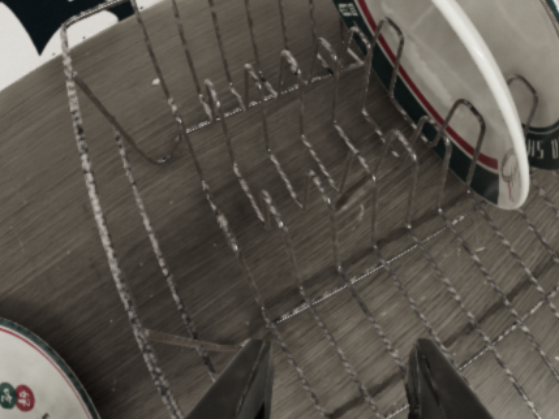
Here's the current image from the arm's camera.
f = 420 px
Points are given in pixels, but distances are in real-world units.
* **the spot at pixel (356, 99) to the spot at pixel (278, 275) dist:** 159 millimetres
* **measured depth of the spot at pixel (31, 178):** 316 millimetres
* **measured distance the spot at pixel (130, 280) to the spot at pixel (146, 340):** 141 millimetres
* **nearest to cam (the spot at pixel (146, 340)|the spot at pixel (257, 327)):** the spot at pixel (146, 340)
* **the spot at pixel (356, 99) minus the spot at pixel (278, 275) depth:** 60 millimetres
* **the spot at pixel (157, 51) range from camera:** 371 millimetres
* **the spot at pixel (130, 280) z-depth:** 277 millimetres
